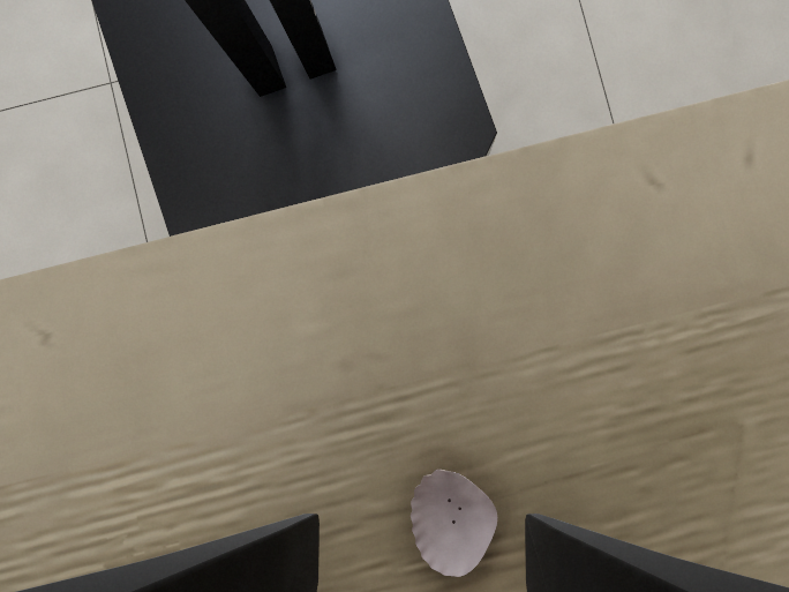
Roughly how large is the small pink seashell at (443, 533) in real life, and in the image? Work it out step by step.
True span ≈ 2.5 cm
Edge pixels: (428, 564), (469, 481)
Apparent span = √((469 − 428)² + (564 − 481)²) = 93 px
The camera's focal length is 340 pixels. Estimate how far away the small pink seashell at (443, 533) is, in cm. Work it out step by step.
Depth = focal length × true span ÷ apparent span = 340 × 2.5 ÷ 93 = 9.1 cm
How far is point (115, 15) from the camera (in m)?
0.61
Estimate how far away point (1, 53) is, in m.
0.87
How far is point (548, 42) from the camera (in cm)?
86.0
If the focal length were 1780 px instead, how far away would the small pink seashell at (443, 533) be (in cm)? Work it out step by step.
Depth = focal length × true span ÷ apparent span = 1780 × 2.5 ÷ 93 = 47.8 cm
